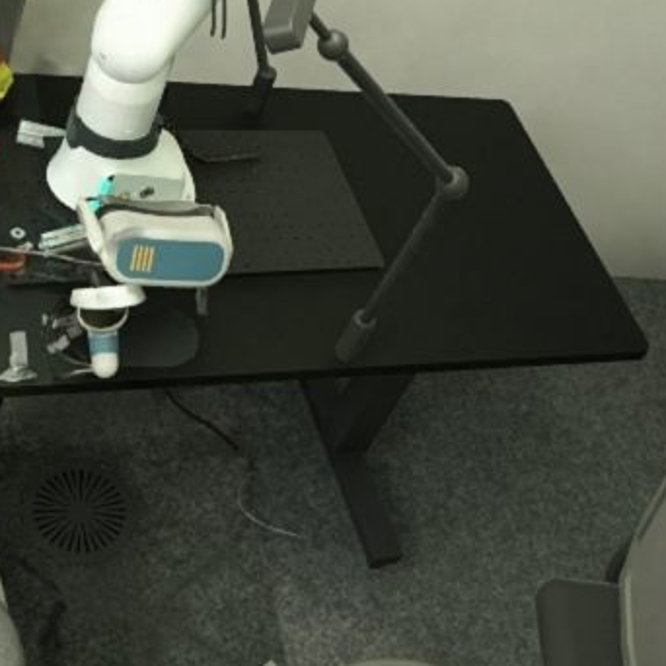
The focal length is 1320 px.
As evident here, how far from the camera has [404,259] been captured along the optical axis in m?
1.762

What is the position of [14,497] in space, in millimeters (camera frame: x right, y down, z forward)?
(-604, 311, 2532)

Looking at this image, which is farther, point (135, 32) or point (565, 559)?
point (565, 559)

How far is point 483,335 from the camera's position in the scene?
6.914 feet

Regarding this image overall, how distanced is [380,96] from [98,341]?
58.2cm

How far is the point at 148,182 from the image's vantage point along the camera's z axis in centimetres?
191.9

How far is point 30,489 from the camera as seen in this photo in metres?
2.550

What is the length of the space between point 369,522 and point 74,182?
1.087 meters

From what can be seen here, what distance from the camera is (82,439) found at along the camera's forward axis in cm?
266.1

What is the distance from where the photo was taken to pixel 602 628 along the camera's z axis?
6.465 ft

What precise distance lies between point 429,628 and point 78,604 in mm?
711

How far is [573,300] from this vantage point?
2235 mm

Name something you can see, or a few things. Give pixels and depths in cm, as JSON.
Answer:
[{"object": "desk", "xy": [491, 259], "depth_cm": 222.8}]

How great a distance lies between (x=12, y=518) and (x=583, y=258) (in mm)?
1163

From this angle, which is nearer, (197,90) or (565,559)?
(197,90)

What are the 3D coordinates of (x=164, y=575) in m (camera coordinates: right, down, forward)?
(-0.321, 0.461, 2.545)

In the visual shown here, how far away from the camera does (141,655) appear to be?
7.982ft

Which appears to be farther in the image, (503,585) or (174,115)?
(503,585)
